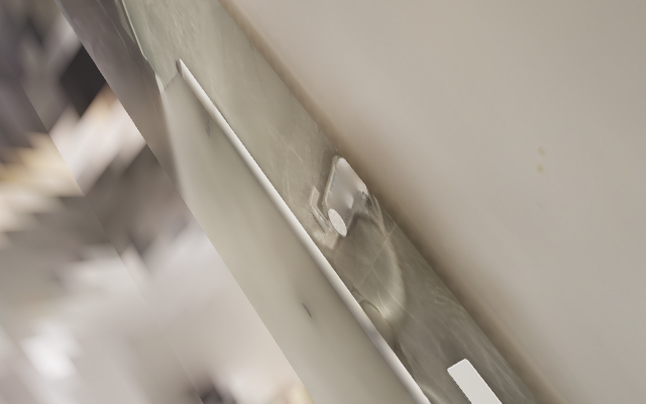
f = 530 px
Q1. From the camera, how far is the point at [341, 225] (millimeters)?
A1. 814 mm.

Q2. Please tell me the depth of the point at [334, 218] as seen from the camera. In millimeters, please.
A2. 824 mm.

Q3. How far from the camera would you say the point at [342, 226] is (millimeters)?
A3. 812 mm.

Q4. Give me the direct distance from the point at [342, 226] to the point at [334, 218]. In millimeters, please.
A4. 20 mm.

